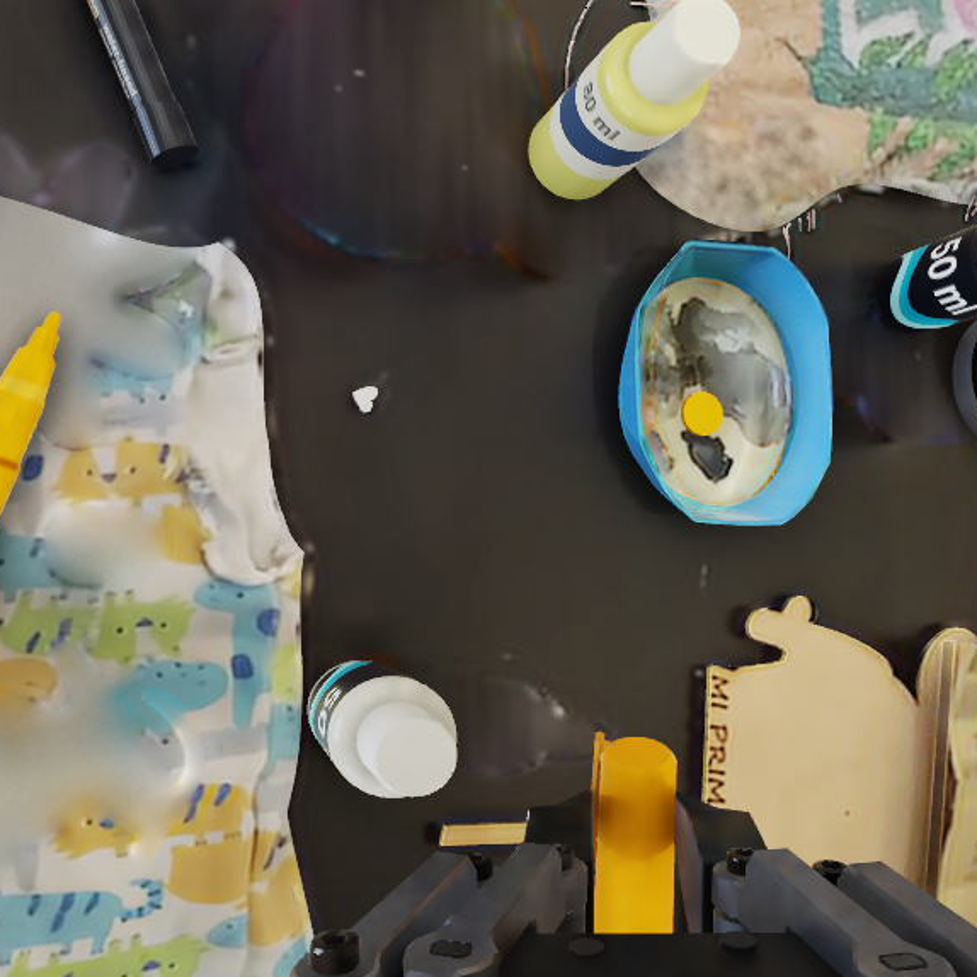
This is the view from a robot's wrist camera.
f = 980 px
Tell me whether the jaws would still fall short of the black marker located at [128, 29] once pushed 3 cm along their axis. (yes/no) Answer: yes
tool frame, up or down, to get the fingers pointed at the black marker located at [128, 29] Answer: up
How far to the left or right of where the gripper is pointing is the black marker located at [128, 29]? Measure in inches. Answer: 6.0 in to the left
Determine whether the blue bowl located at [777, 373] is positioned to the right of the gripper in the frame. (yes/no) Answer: yes
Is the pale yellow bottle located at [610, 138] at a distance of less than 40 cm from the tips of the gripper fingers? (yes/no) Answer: yes
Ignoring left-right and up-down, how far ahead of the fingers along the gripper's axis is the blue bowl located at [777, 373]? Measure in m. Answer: 0.166 m
